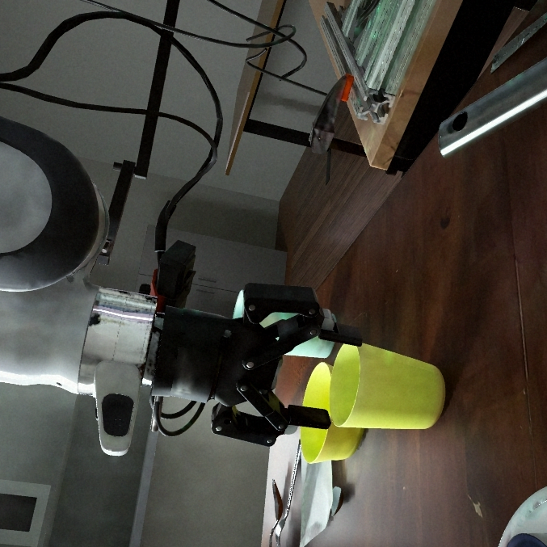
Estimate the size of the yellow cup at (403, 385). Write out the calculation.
Physical size: about 10.5 cm
Edge pixels: (329, 384), (445, 387)
Apparent size = sqrt((445 - 329)^2 + (387 - 384)^2) = 116 px
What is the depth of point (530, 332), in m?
0.414
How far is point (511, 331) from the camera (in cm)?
43.6
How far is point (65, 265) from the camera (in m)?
0.372
